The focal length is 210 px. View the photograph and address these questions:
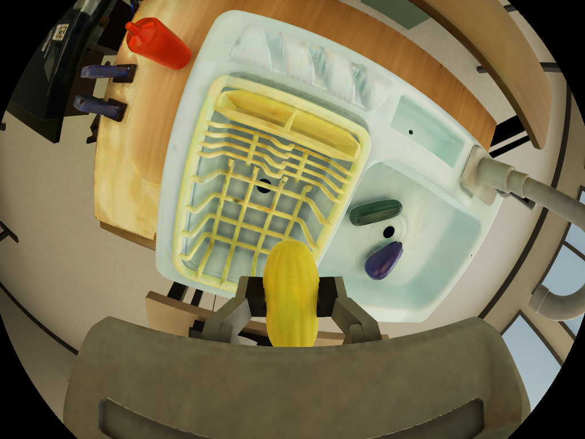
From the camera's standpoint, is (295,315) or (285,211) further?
(285,211)

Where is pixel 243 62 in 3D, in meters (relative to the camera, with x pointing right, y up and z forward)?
(-0.035, 0.111, 0.118)

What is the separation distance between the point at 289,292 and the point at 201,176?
12.6 centimetres

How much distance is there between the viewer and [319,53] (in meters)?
0.117

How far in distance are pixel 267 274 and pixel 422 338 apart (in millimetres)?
79

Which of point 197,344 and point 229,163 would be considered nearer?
point 197,344

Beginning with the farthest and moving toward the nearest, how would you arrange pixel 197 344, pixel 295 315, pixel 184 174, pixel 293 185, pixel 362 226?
pixel 362 226, pixel 293 185, pixel 184 174, pixel 295 315, pixel 197 344

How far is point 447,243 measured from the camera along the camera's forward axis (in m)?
0.261

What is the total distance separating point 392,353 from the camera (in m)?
0.062

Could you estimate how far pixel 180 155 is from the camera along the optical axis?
0.144m

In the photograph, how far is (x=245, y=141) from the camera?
176mm

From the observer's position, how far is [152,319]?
0.355 m

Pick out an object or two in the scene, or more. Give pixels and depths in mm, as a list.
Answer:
- yellow dish rack (296,112): 135 mm
- red squeeze bottle (167,50): 122 mm
- grey faucet spout (528,187): 100 mm
- purple eggplant (391,254): 243 mm
- dark green cucumber (377,207): 220 mm
- blue clamp (119,108): 171 mm

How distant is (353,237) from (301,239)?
71 mm

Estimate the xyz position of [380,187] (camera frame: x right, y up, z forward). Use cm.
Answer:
(10.4, 3.7, 23.3)

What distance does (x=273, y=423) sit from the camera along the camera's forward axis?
4.3cm

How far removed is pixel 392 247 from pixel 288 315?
0.195 m

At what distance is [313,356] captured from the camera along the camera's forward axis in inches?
2.53
